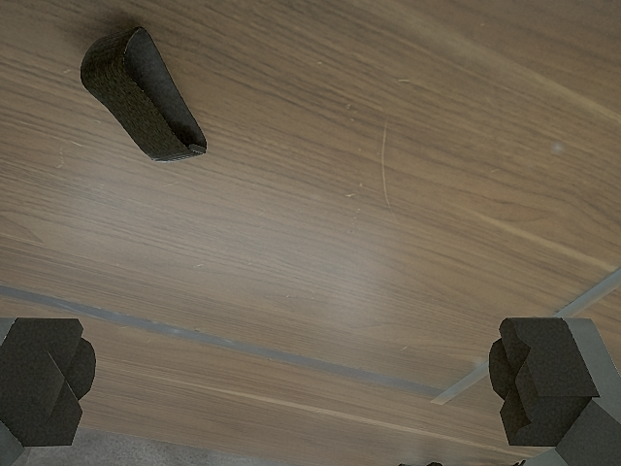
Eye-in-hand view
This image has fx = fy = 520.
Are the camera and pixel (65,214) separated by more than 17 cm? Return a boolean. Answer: True
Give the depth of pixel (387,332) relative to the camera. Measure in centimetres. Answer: 50.1 cm.
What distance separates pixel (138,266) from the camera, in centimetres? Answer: 43.2 cm.
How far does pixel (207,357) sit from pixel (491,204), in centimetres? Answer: 32.3 cm.
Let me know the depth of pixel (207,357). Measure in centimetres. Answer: 53.7 cm.
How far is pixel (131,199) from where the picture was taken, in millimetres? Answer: 377 mm.
